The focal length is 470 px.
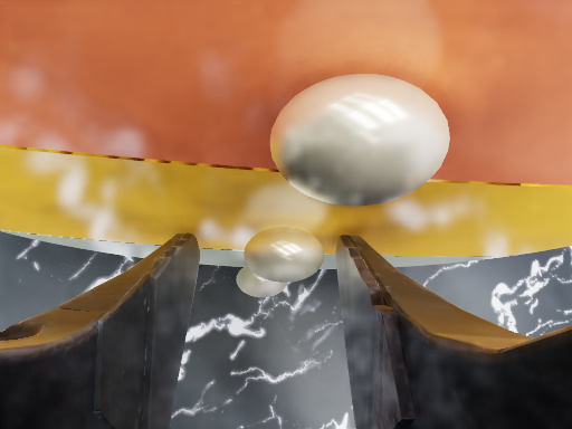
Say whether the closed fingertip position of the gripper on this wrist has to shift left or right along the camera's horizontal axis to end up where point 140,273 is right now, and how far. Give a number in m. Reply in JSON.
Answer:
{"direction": "left", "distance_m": 0.028}

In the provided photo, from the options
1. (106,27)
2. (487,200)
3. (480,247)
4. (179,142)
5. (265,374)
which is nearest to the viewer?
(106,27)

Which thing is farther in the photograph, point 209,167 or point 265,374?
point 265,374

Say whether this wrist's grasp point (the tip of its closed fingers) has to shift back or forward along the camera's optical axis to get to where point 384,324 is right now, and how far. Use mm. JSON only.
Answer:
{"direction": "back", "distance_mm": 56}

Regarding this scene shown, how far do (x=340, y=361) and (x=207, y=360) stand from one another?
74 mm

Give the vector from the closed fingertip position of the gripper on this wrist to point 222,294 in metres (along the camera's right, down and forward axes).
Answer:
(-0.030, 0.041, 0.121)

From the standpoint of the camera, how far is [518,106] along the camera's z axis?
67 mm

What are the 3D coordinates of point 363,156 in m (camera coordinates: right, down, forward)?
(0.009, -0.006, 0.053)

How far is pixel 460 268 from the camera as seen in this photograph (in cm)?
29.0

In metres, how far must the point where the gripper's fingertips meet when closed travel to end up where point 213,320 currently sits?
0.133

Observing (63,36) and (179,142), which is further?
(179,142)

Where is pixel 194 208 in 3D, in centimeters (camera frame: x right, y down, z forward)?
(-2.3, -0.2, 11.8)

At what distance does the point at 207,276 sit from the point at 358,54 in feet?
0.731

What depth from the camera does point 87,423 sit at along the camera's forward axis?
79 mm

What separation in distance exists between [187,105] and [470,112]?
0.041m

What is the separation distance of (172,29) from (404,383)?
66 millimetres

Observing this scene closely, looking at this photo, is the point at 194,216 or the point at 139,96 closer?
the point at 139,96

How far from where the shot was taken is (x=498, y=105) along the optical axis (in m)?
0.067

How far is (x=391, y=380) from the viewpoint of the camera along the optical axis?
83 millimetres

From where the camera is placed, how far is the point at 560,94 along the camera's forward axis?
0.210 feet

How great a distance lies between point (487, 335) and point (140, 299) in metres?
0.067

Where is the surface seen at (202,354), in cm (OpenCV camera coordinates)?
(-4.5, 7.6, 25.5)

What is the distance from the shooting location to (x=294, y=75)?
0.061m

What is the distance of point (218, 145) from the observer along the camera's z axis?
0.266 ft

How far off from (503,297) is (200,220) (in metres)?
0.229

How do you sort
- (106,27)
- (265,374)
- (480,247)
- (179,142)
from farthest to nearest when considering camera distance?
(265,374), (480,247), (179,142), (106,27)

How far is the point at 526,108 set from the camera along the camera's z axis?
6.8cm
